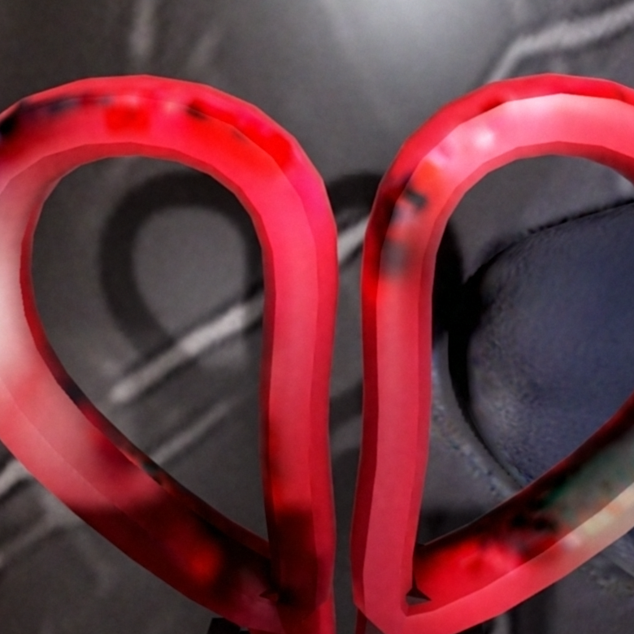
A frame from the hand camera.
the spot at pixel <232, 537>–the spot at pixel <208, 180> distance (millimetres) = 80
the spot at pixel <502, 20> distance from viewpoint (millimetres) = 122
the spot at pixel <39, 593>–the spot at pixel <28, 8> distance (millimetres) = 127
